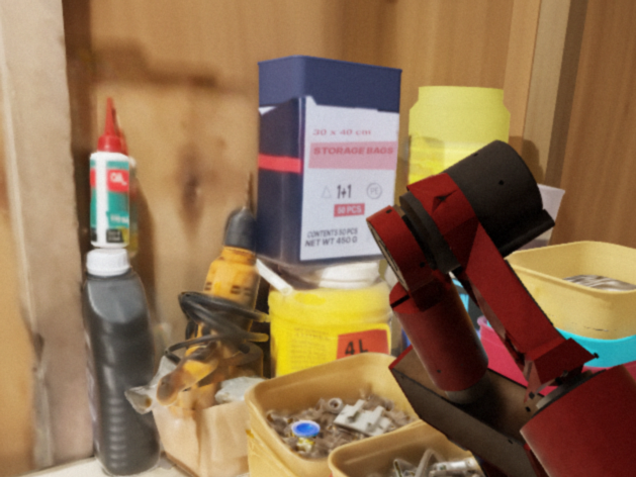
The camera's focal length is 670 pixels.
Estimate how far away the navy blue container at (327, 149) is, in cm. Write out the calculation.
Actual size ≈ 24.1 cm
Edges: (326, 265), (329, 58)
Size in pixels = sqrt((329 - 326)^2 + (265 - 58)^2) = 207 px
Distance = focal length * actual size / size in pixels = 670 * 24.1 / 207 = 78.0 cm
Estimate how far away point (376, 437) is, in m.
0.63
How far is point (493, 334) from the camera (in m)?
0.68
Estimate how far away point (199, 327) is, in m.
0.77
